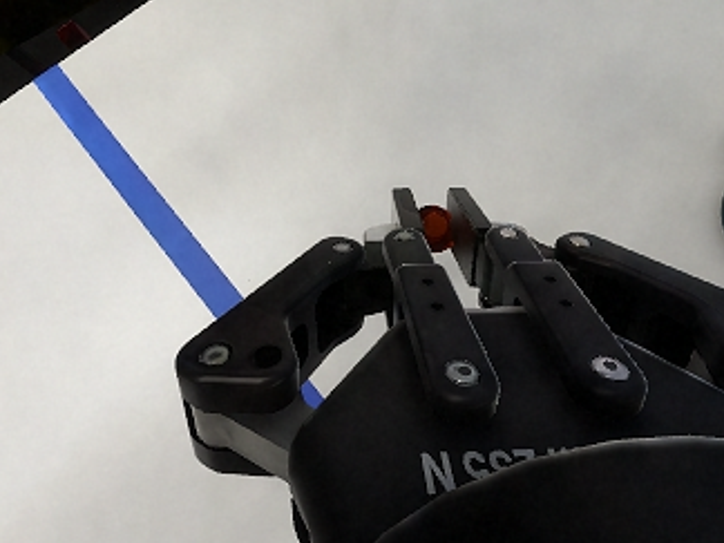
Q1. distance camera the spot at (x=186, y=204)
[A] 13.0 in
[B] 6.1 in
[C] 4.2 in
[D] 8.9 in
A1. A

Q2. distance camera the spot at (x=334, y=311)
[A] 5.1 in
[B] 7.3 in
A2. A

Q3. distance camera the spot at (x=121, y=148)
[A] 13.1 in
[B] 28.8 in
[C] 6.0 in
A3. A

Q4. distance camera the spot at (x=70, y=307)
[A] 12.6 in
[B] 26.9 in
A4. A

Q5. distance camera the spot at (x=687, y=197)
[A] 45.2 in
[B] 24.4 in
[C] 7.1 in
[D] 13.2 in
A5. D

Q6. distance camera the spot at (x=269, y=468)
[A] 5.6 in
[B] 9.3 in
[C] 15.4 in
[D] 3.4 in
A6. D

